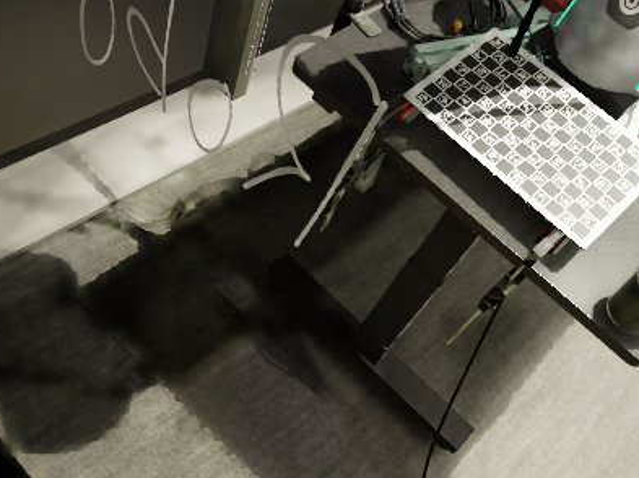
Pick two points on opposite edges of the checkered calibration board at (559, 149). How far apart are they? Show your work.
True span ≈ 30.1 cm
Edges: (451, 58), (627, 207)
Span in pixels = √((627 - 451)² + (207 - 58)²) = 231 px
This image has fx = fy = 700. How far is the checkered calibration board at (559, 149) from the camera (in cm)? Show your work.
Depth = focal length × true span / span in pixels = 700 × 30.1 / 231 = 91.2 cm
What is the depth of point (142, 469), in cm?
138.6
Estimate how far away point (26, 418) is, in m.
1.383
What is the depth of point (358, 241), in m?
1.825
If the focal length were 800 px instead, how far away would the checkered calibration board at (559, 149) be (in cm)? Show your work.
Depth = focal length × true span / span in pixels = 800 × 30.1 / 231 = 104.2 cm
